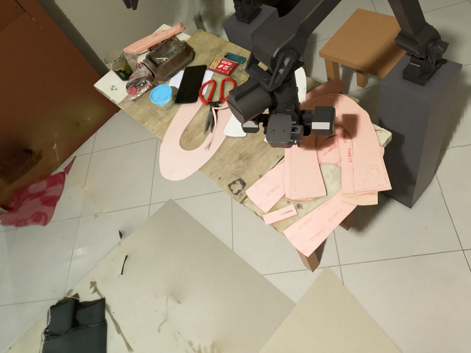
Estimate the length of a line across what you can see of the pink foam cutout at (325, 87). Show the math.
True size: about 10.2 cm
Edges: (309, 92), (346, 83)
Size in the image = sqrt((346 - 309)^2 + (92 - 83)^2) = 38 px
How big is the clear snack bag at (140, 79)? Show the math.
True size: about 10.4 cm
Edges: (126, 90), (150, 72)
Size in the image = sqrt((150 - 126)^2 + (90 - 72)^2) = 30 px
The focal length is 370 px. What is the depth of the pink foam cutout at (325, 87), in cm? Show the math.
Depth = focal length * true size / size in the image = 370 * 10.2 / 38 = 99.3 cm
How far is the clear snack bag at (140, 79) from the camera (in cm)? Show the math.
Depth = focal length * true size / size in the image = 370 * 10.4 / 30 = 128.3 cm
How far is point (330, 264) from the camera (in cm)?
137.3
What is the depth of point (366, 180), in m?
0.83
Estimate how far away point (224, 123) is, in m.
1.06
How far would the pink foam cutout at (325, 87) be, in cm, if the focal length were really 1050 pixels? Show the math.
Depth = focal length * true size / size in the image = 1050 * 10.2 / 38 = 281.8 cm
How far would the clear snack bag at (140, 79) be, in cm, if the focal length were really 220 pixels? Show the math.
Depth = focal length * true size / size in the image = 220 * 10.4 / 30 = 76.3 cm
